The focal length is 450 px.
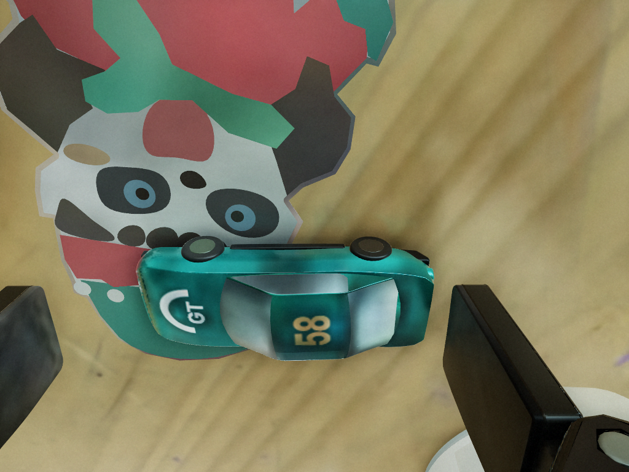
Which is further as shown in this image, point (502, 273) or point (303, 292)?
point (502, 273)

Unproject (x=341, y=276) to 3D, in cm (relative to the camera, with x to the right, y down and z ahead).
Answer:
(0.6, 0.9, 9.8)

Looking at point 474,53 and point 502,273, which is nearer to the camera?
point 474,53

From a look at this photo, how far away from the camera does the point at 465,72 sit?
0.088 m

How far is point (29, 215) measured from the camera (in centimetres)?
10.7

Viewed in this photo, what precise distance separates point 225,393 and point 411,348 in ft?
0.198

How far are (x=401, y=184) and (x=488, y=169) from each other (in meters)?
0.019

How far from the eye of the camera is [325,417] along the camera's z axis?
149 mm

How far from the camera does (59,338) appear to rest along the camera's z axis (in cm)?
13.0

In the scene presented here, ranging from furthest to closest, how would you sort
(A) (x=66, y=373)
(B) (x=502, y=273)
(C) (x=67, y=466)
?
(C) (x=67, y=466), (A) (x=66, y=373), (B) (x=502, y=273)

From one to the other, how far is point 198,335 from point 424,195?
64mm

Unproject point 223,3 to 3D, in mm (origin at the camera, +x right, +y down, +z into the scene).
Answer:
(-17, -43, 82)

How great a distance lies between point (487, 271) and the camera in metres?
0.115

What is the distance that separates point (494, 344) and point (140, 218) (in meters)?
0.082

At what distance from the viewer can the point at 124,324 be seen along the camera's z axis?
12.6 cm

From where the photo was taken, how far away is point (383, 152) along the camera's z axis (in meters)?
0.098

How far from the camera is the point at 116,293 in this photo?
12.0cm
